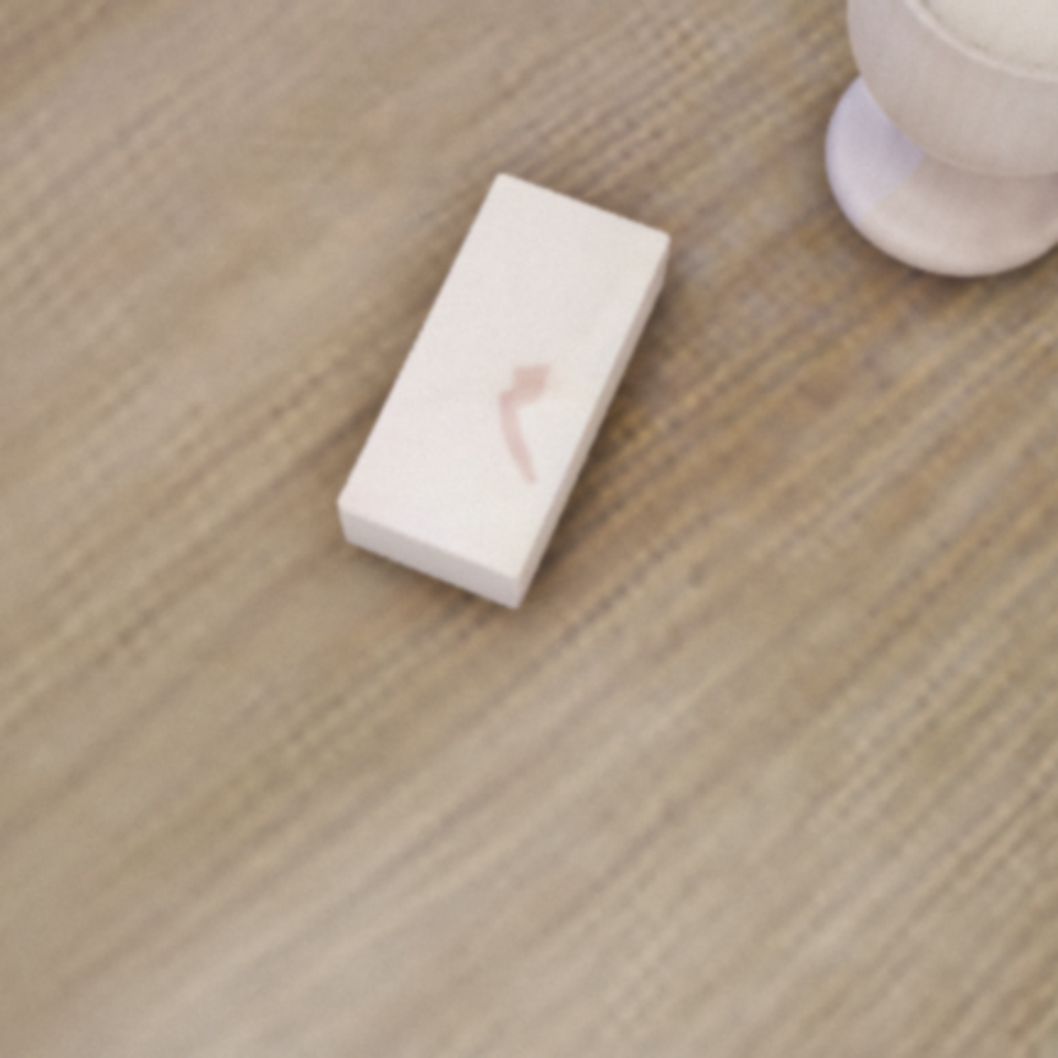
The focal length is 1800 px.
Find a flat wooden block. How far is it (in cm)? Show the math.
Pixel: (456, 500)
Edges: (421, 571), (584, 203)
Apparent size = √((584 − 421)² + (571 − 203)²) = 402 px
True size ≈ 6.2 cm
Distance from the camera = focal length × true size / apparent size = 1800 × 6.2 / 402 = 27.8 cm
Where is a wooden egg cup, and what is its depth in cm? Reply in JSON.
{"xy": [909, 175], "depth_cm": 28.6}
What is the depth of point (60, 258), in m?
0.29
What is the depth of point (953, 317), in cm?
28.7
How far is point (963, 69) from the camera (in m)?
0.24
